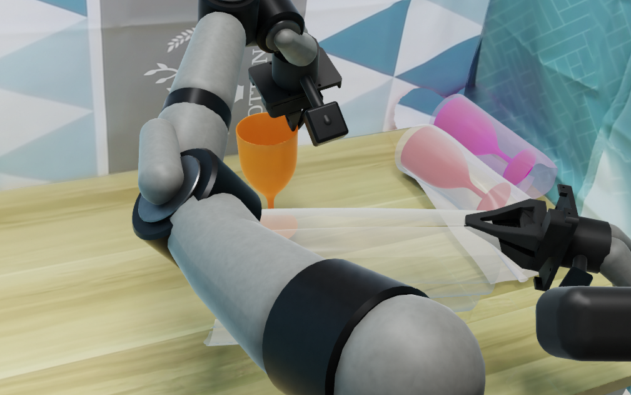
(1) camera to the orange wine glass at pixel 271,162 distance pls
Report lengths in inches.
Solution: 38.1
(2) Quick one: depth of the spot at 117,356, in inches?
Solution: 35.2
(3) Q: distance between the spot at 155,392 and the orange wine glass at pixel 271,162, in inches?
Solution: 12.5
(4) i need the depth for the spot at 533,235
Report lengths in inches.
Solution: 29.9
(5) Judging by depth only, is the spot at 322,305 nearer to the viewer than the spot at 155,392? Write 1 for yes and 0 for no.
Solution: 1
(6) How far back from the lens is the spot at 343,394, in inches?
Solution: 14.7
(7) Say whether the spot at 174,342 is located less than 21 inches from the camera that shot this. Write 1 for yes and 0 for no.
Solution: 0
